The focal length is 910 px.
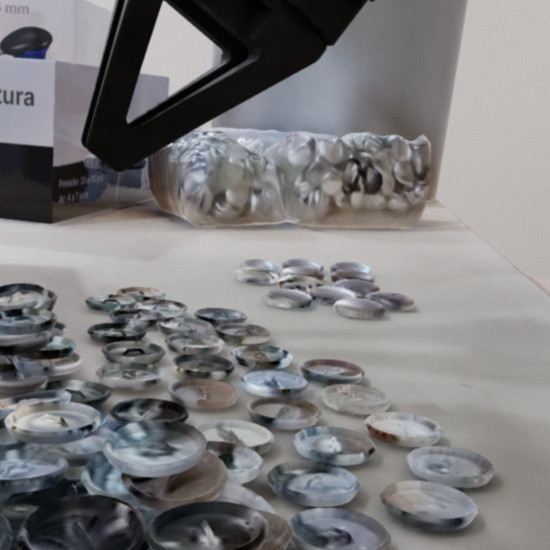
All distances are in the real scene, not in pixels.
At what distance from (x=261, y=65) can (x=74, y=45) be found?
0.573 metres

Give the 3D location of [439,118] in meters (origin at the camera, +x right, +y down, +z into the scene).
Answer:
(0.156, -0.148, 0.881)

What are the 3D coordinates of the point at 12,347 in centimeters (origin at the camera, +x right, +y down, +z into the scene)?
(-7.4, 2.0, 25.5)

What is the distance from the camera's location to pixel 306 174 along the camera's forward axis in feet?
2.140

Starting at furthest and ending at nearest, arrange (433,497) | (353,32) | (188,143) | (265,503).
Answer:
1. (353,32)
2. (188,143)
3. (433,497)
4. (265,503)

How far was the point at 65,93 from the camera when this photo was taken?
0.570 meters

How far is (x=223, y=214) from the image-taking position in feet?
2.024

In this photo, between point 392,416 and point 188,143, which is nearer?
point 392,416

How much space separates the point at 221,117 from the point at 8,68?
345 mm

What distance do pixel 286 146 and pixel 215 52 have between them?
0.901 ft

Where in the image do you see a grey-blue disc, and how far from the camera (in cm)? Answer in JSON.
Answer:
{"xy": [321, 491], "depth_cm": 19.7}

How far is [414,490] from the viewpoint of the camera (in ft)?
0.663

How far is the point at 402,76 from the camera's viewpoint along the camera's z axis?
32.69 inches

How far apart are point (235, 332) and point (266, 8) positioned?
0.363ft

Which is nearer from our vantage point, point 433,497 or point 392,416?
point 433,497

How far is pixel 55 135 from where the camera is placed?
22.11 inches

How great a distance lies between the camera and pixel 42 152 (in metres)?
0.563

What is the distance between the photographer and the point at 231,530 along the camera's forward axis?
0.150 meters
